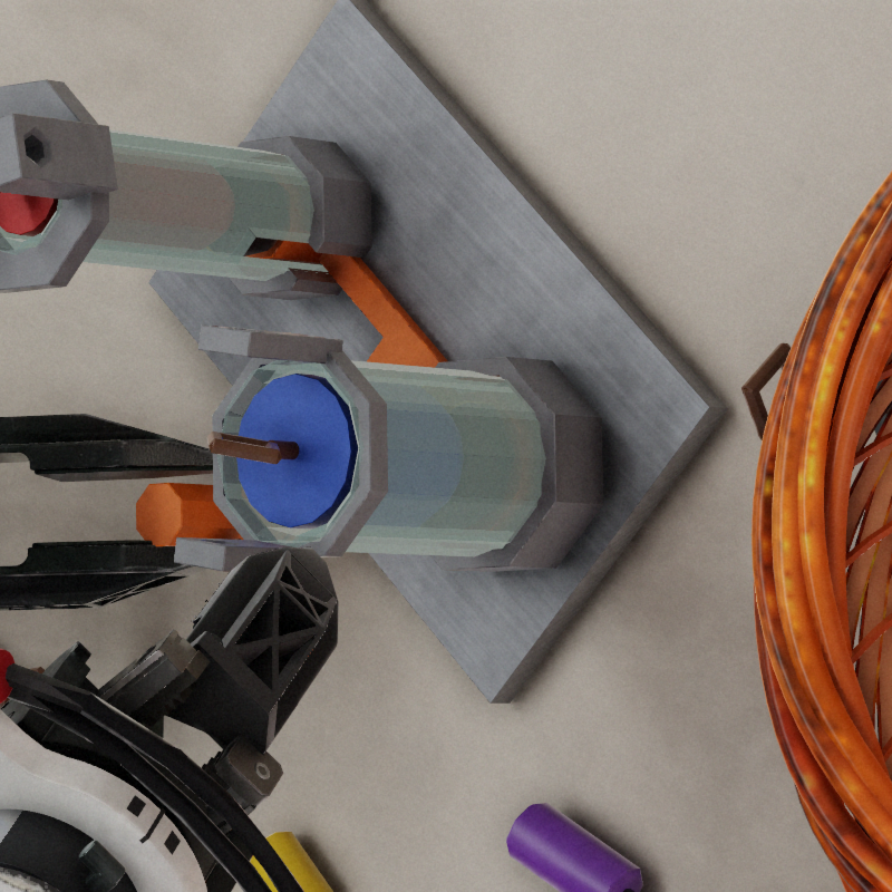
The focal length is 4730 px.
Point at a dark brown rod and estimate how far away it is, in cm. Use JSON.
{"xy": [776, 360], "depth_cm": 107.6}
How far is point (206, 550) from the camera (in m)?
1.099
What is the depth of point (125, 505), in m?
1.286
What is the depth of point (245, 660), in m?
1.010
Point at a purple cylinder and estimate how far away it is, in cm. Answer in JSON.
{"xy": [607, 871], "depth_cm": 116.1}
